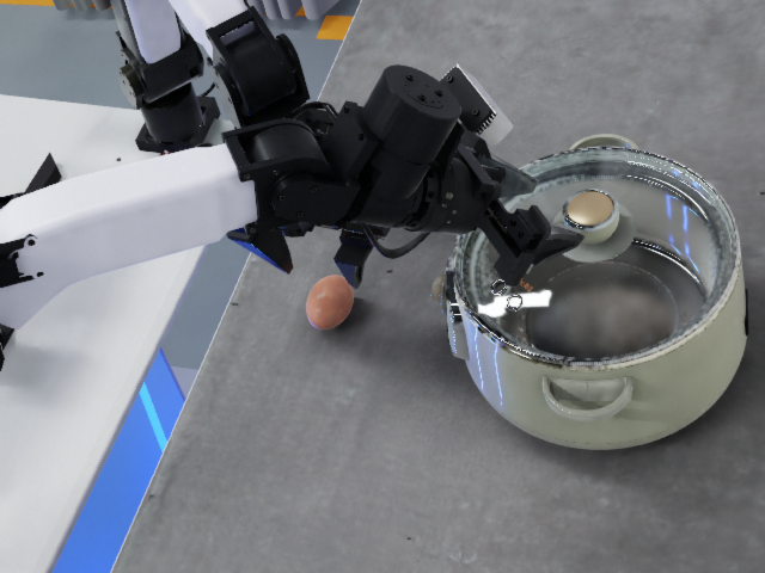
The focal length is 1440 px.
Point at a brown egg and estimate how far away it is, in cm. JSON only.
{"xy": [337, 305], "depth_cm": 134.6}
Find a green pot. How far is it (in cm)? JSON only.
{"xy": [662, 392], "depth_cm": 115.1}
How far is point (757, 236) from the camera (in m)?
1.348
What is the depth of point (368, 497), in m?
1.244
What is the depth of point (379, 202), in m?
1.013
